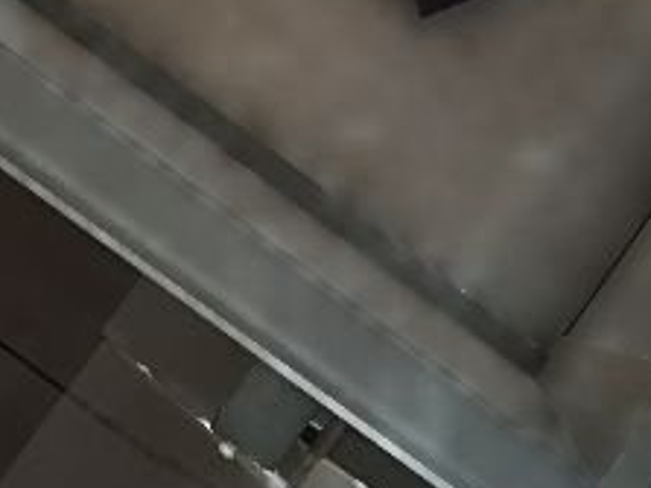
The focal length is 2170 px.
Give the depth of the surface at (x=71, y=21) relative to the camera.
Its depth is about 414 millimeters.
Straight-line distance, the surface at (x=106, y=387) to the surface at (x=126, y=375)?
My estimate is 19 millimeters.
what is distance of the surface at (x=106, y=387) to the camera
644 millimeters from the camera.
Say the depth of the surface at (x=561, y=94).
That's 437 millimeters.
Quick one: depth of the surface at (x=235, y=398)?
The surface at (x=235, y=398) sits about 487 millimeters away.
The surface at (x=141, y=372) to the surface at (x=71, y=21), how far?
Estimated: 214 millimeters.
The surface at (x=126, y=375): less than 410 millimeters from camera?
No.
